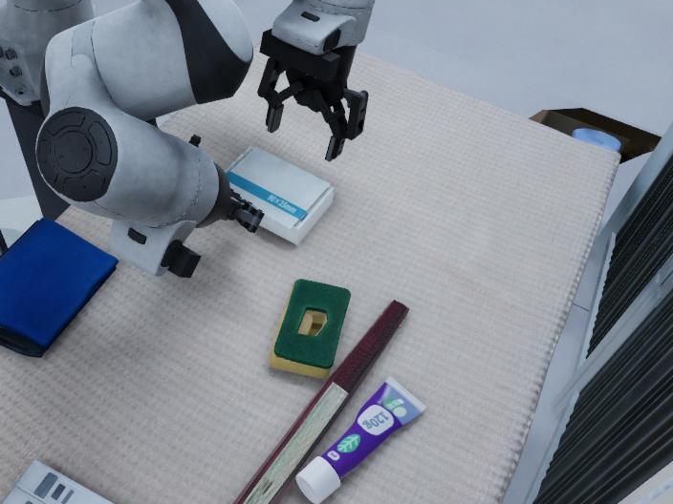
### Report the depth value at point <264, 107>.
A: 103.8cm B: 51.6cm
A

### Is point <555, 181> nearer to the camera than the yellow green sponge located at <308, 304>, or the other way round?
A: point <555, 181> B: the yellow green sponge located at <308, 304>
B

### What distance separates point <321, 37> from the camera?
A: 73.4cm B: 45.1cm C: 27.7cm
A

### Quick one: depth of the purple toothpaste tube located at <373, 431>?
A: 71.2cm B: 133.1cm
A

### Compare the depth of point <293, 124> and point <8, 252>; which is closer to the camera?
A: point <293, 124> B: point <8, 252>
B

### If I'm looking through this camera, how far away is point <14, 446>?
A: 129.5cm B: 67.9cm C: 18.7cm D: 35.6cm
B

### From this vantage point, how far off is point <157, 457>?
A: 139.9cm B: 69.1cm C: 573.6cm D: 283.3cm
B

